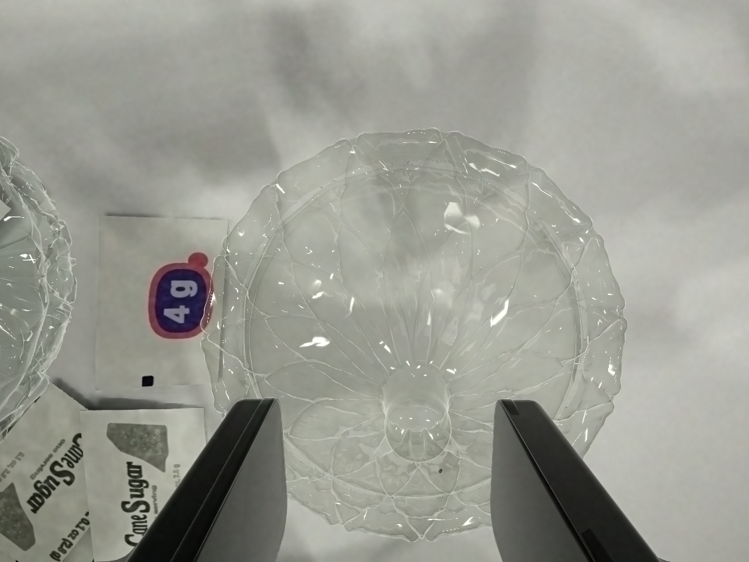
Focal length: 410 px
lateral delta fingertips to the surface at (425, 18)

0.011m to the right.

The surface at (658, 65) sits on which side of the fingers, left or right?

Right.

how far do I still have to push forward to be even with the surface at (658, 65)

Roughly 0.065m.

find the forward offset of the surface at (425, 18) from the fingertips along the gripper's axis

Roughly 0.068m.

